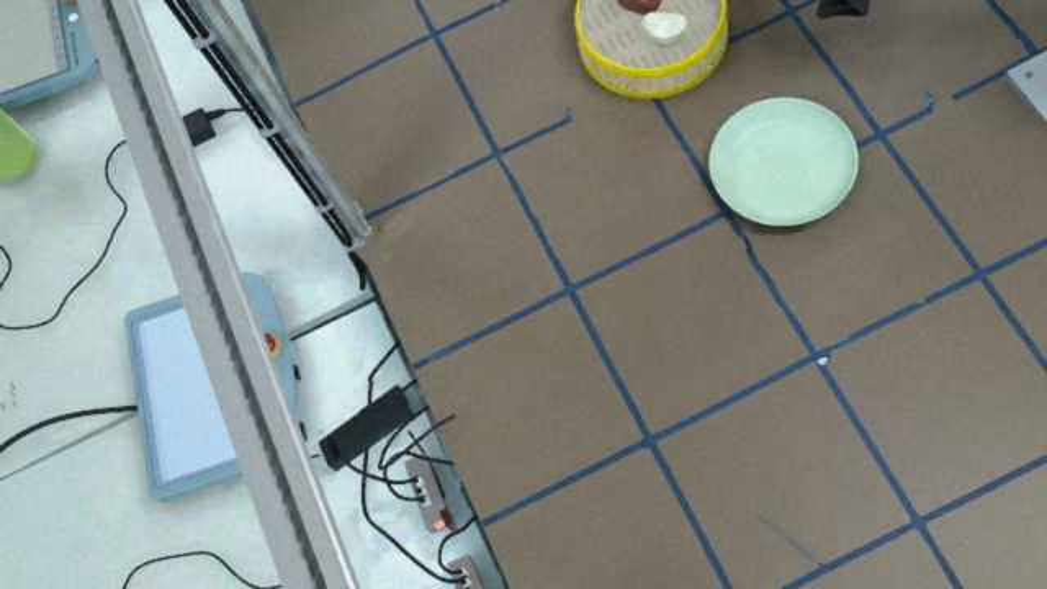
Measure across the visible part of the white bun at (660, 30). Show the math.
Real size ≈ 6.2 cm
Opposite edges: (643, 30), (686, 30)
Size in the image = 686 - 643 = 43 px
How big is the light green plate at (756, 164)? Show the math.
Real size ≈ 19.8 cm
Opposite edges: (709, 161), (858, 161)
Size in the image = 858 - 709 = 149 px
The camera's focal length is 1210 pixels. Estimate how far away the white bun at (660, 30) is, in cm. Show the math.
Distance = focal length × real size / size in the image = 1210 × 6.2 / 43 = 174.5 cm
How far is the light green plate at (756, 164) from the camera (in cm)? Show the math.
Distance = focal length × real size / size in the image = 1210 × 19.8 / 149 = 160.8 cm
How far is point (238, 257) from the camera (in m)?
1.867
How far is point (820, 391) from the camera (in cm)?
153.9
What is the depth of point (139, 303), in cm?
186.6
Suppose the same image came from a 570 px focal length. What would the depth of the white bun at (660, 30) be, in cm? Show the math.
Distance = focal length × real size / size in the image = 570 × 6.2 / 43 = 82.2 cm
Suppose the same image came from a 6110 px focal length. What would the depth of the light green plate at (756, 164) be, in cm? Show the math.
Distance = focal length × real size / size in the image = 6110 × 19.8 / 149 = 811.9 cm
